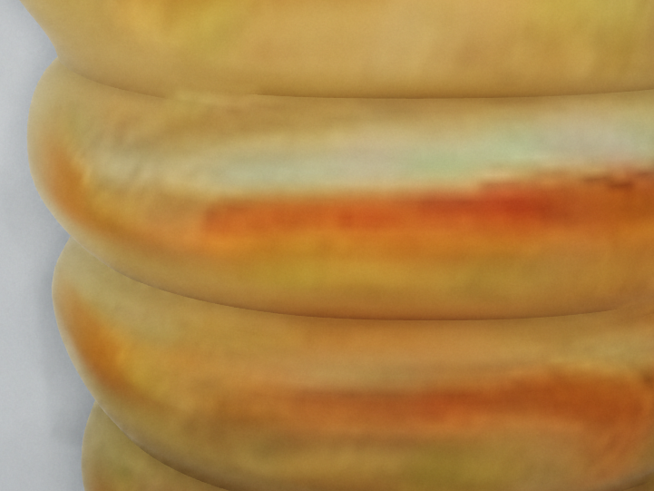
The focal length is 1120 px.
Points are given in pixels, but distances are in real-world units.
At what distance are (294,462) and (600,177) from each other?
3.1cm

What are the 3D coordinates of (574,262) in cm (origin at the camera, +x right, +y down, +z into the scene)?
(1.7, 0.1, 7.8)

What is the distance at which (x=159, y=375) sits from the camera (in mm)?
87

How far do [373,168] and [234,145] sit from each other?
0.40 inches

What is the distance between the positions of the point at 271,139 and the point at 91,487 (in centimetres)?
4.5

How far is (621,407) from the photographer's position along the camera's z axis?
8.3cm

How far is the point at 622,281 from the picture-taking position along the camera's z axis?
8.1 cm

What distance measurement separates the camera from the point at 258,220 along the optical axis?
0.078 metres

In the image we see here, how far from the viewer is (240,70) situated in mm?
77

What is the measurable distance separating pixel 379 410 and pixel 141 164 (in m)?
0.025

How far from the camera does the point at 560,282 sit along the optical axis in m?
0.079

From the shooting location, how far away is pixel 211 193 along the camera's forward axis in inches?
3.11

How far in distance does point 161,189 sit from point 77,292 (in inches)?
0.78

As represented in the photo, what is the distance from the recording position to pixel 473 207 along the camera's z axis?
0.249 feet

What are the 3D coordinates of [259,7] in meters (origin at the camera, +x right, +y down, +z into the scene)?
(-0.004, -0.016, 0.073)

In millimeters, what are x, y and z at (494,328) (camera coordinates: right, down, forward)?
(12, 6, 83)

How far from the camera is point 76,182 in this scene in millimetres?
87
